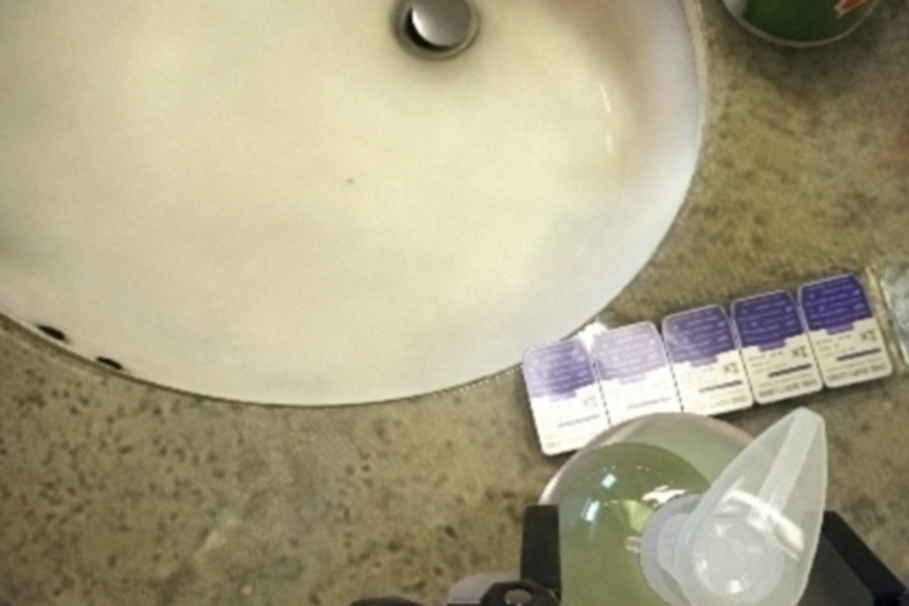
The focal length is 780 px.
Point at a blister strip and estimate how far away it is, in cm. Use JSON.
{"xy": [804, 355], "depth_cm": 31.8}
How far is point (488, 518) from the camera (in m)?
0.310
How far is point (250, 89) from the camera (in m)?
0.495
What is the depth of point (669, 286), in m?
0.332
